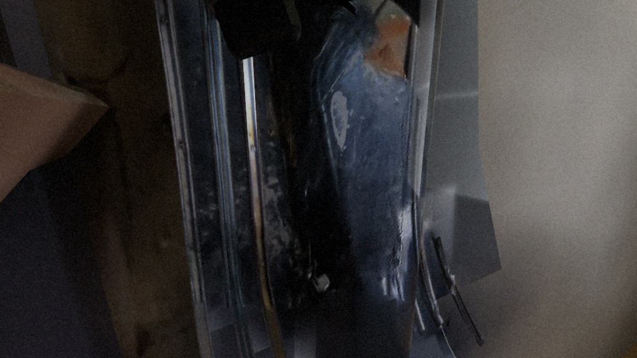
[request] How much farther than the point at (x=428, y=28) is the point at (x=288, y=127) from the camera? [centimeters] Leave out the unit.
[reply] 6.0
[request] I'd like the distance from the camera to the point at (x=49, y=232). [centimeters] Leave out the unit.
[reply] 37.6
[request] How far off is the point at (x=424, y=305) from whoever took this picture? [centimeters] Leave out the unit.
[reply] 62.4
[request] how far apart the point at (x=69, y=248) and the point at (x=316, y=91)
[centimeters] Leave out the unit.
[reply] 42.7
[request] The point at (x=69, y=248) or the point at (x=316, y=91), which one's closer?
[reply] point at (x=316, y=91)
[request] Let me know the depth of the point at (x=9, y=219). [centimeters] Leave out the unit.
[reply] 35.3
